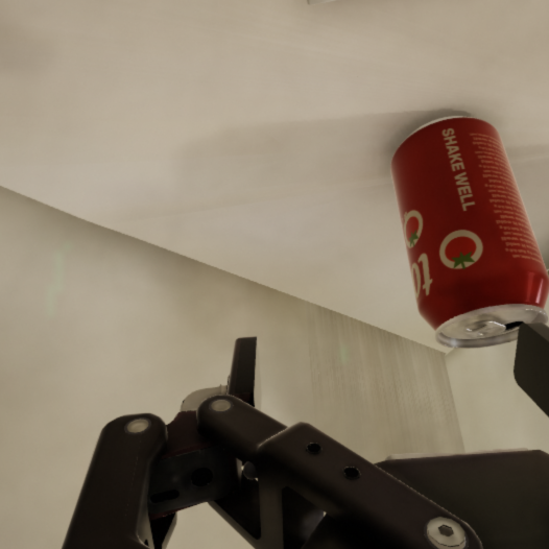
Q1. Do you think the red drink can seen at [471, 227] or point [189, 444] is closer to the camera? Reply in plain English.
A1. Point [189, 444] is closer.

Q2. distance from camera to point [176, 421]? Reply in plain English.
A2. Point [176, 421] sits about 11.8 cm away.

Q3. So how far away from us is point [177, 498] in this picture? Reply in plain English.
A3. Estimated at 10.9 cm.

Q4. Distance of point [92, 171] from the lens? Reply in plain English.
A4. Depth: 30.9 cm.

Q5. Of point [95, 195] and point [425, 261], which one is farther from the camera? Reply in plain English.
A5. Point [95, 195].

